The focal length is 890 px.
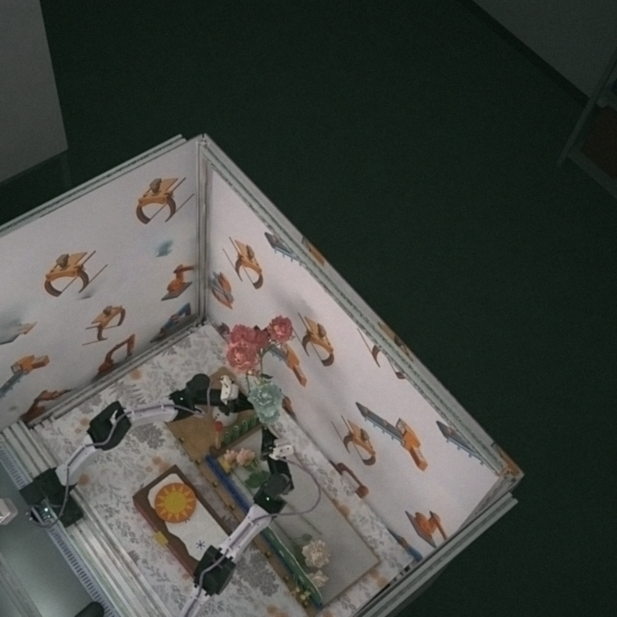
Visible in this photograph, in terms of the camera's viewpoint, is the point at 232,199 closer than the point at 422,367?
No

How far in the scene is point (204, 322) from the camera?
128.55 inches

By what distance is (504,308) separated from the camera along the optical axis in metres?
4.332

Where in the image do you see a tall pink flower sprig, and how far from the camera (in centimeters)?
(243, 357), 243.3 centimeters

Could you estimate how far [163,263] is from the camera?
287.1 centimetres

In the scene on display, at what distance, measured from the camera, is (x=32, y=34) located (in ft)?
10.165

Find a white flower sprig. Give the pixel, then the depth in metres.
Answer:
(310, 557), 2.768 metres

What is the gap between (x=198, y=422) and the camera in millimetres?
3034

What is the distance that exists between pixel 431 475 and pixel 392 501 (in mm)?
364

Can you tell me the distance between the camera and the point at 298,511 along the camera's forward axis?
9.547 ft

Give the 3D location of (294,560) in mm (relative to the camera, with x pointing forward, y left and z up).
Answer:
(2699, 43, -762)

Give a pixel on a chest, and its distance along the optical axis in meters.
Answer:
[142,502], 2.798 meters

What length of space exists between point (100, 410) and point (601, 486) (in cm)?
220.8

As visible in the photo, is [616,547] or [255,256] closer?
[255,256]

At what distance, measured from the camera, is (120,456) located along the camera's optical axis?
116.45 inches

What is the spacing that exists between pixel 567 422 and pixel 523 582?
2.571ft

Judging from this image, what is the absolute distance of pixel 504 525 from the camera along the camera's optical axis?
3.763 m

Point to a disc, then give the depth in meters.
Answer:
(172,499), 2.803 meters

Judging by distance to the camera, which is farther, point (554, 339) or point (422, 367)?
point (554, 339)

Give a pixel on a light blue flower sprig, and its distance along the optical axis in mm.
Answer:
(268, 414), 2476 mm

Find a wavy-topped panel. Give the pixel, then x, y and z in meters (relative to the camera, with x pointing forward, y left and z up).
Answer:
(285,553), at (2.740, 0.070, -0.751)

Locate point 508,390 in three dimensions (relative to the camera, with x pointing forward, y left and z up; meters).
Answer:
(4.099, -0.917, -0.378)

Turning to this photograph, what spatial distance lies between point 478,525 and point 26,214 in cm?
135.6
